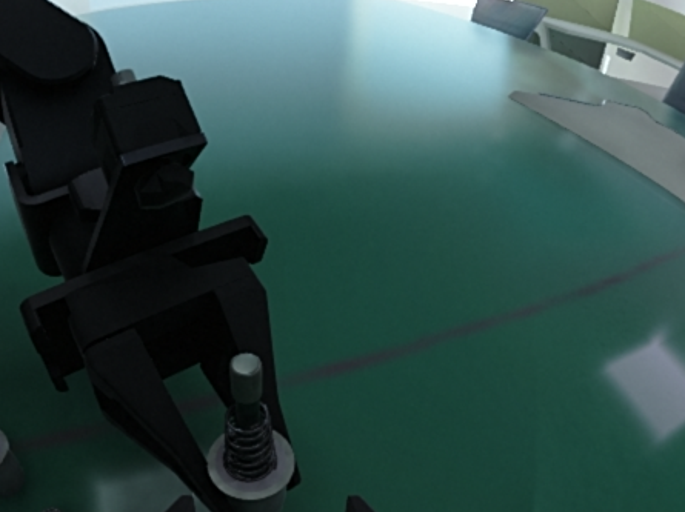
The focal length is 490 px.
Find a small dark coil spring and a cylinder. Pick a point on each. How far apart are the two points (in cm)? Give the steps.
Small dark coil spring: pixel (267, 422), depth ≈ 14.5 cm
Cylinder: pixel (248, 497), depth ≈ 15.5 cm
Difference across the image ≈ 2.9 cm
Depth difference = 15.5 − 14.5 = 1.0 cm
Total distance = √(difference across the image² + depth difference²) = √(2.9² + 1.0²) = 3.1 cm
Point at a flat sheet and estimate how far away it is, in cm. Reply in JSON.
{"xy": [662, 162], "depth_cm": 65.2}
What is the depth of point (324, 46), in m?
1.04
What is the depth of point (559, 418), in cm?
28.1
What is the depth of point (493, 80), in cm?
90.7
